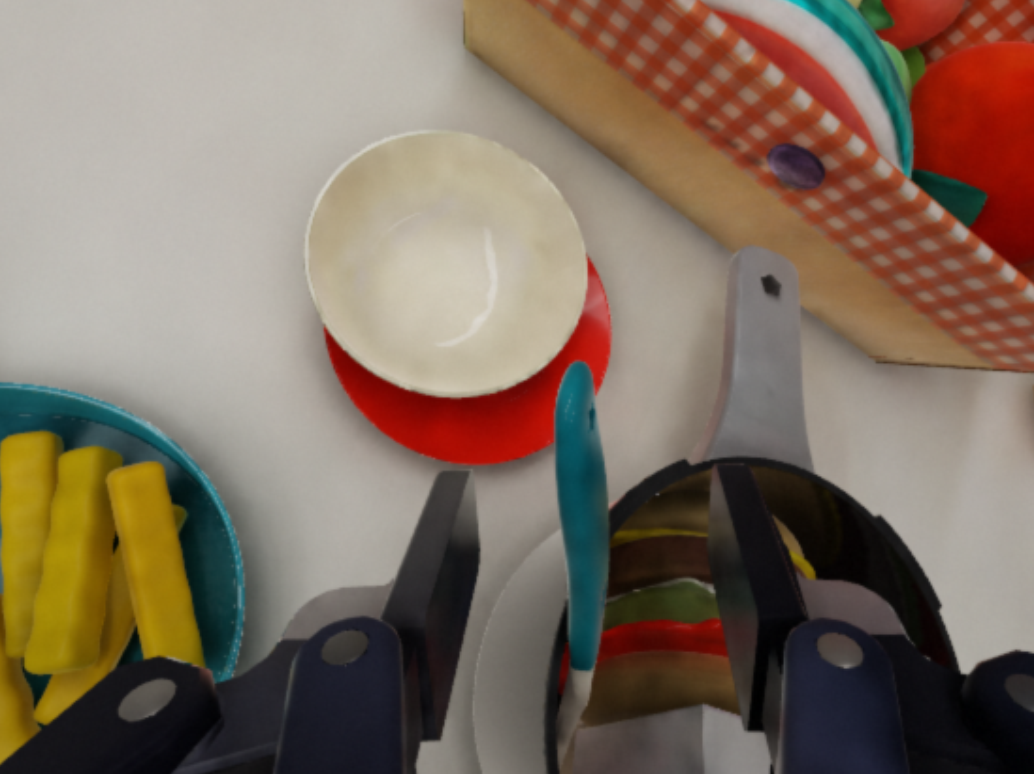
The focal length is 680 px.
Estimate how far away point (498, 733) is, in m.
0.165
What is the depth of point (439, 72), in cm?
26.1
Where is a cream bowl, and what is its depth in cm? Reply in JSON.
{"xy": [462, 236], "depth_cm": 23.5}
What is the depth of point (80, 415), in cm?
18.3
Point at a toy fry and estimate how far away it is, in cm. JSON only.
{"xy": [142, 535], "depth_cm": 16.4}
